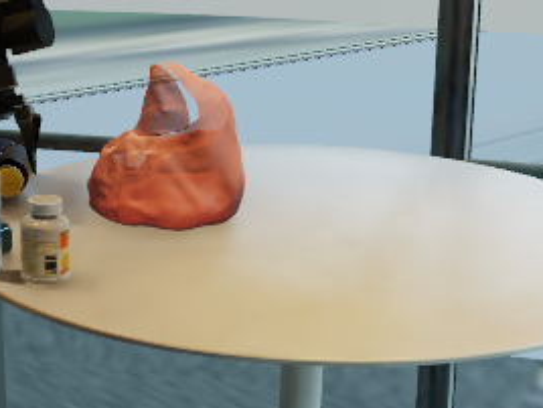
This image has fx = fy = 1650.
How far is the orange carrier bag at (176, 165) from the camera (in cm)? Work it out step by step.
Physical span ~ 19.7 cm
Edges: (144, 226), (218, 89)
Apparent span = sqrt((218 - 144)**2 + (226 - 89)**2) = 156 px
Distance = focal length * physical span / apparent span = 1650 * 19.7 / 156 = 208.4 cm
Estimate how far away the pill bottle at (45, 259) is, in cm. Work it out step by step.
Physical span ~ 7.9 cm
Edges: (45, 215), (45, 283)
Apparent span = 283 - 215 = 68 px
Distance = focal length * physical span / apparent span = 1650 * 7.9 / 68 = 191.7 cm
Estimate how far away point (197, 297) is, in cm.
187.2
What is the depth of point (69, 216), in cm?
215.6
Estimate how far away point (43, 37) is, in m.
2.114
